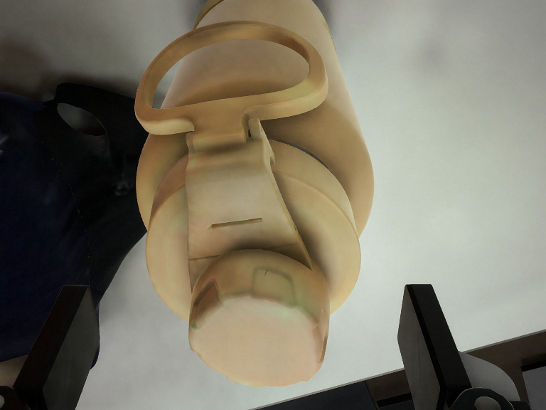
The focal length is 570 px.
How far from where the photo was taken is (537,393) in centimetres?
171.5

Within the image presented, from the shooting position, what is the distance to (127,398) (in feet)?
1.856

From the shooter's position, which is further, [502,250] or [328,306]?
[502,250]

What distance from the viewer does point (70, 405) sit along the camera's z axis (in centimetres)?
14.0

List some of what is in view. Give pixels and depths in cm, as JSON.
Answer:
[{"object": "yellow water bottle", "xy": [275, 181], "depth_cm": 16.2}]

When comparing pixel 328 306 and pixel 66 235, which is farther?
pixel 66 235

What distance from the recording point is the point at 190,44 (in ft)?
0.644

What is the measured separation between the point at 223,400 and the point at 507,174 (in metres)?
0.344

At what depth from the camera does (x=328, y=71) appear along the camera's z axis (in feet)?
0.785

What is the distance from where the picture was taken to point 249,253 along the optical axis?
0.168 m

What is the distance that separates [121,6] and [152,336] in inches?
11.57

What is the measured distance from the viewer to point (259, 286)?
159mm

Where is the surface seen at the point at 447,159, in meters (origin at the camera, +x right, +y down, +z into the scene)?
(0.131, -0.034, 0.424)

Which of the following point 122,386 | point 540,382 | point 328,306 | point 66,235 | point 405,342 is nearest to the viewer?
point 405,342

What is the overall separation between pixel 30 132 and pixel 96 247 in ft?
0.322

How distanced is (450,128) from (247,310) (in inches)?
11.78

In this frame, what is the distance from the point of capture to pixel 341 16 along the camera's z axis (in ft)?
1.212

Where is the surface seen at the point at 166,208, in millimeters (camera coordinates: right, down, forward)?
(-33, 1, 172)
